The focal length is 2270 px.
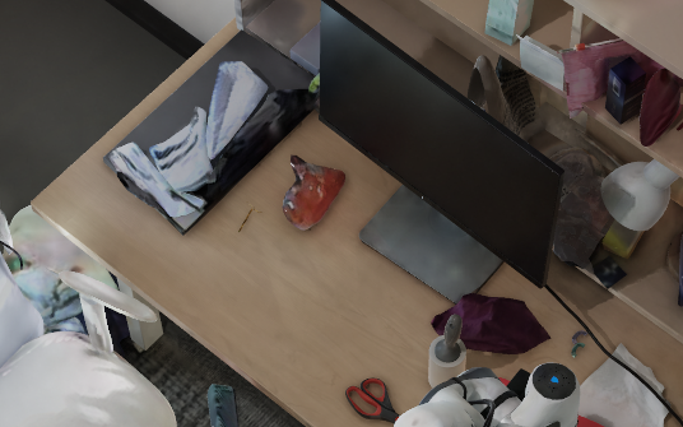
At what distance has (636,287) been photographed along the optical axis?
4123 mm

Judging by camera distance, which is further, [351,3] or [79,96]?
[79,96]

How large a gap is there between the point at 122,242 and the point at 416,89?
0.71m

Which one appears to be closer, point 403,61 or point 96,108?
point 403,61

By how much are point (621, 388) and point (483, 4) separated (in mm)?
730

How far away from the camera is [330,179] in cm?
424.9

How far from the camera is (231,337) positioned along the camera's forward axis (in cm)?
410.8

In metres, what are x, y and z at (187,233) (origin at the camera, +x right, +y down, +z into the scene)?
(-0.286, 0.038, 4.226)

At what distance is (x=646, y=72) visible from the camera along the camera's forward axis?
373.1 cm

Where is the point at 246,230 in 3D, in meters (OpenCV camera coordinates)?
(-0.177, 0.031, 4.228)

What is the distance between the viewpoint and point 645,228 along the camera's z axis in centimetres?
392.9

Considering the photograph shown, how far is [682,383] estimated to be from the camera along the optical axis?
158.91 inches

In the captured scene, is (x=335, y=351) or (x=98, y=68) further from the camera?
(x=98, y=68)

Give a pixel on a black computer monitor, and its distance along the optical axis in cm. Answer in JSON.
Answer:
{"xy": [473, 217], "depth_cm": 396.7}

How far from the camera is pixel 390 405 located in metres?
4.01

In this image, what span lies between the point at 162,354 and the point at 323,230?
86.9cm

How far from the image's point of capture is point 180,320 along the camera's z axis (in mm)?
4129

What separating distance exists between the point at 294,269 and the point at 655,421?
2.346 ft
